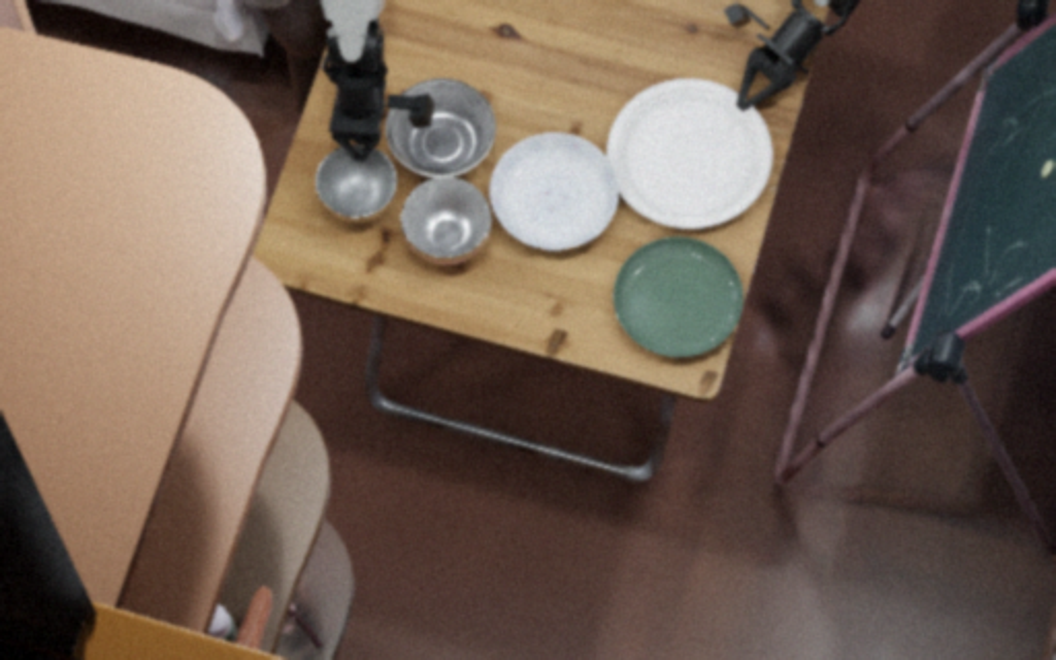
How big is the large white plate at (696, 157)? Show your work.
Actual size ≈ 22.8 cm
Endpoints: (616, 179), (766, 126)
Apparent size = √((766 − 616)² + (179 − 126)²) = 159 px
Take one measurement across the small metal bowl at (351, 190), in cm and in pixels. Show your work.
Actual size ≈ 11.1 cm
Endpoints: (316, 184), (395, 184)
Apparent size = 395 − 316 = 79 px
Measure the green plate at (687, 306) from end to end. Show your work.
Actual size ≈ 17.9 cm
Endpoints: (613, 297), (741, 297)
Apparent size = 741 − 613 = 128 px
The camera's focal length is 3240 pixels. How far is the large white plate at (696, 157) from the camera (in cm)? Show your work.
Distance from the camera = focal length × actual size / apparent size = 3240 × 22.8 / 159 = 464.6 cm
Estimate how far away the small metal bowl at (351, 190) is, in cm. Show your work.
Distance from the camera = focal length × actual size / apparent size = 3240 × 11.1 / 79 = 455.2 cm
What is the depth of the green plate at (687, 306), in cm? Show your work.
Distance from the camera = focal length × actual size / apparent size = 3240 × 17.9 / 128 = 453.1 cm
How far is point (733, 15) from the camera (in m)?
4.591
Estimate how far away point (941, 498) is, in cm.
511.1
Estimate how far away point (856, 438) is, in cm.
515.2
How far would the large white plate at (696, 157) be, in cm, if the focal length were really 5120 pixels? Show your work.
Distance from the camera = focal length × actual size / apparent size = 5120 × 22.8 / 159 = 734.2 cm
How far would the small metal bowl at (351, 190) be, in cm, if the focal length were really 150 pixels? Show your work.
Distance from the camera = focal length × actual size / apparent size = 150 × 11.1 / 79 = 21.1 cm
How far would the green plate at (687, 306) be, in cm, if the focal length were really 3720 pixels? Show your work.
Distance from the camera = focal length × actual size / apparent size = 3720 × 17.9 / 128 = 520.2 cm
